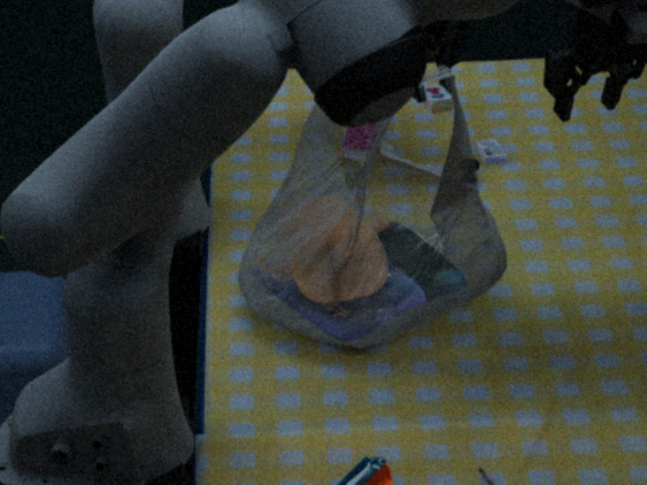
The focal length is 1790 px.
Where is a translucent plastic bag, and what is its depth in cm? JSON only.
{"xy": [410, 243], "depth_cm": 213.3}
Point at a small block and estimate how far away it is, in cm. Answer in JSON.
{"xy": [434, 105], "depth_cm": 242.9}
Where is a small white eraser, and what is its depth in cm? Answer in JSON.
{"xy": [488, 147], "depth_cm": 258.1}
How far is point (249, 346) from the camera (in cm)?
218.6
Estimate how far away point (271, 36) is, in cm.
162.2
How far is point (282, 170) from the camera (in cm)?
256.6
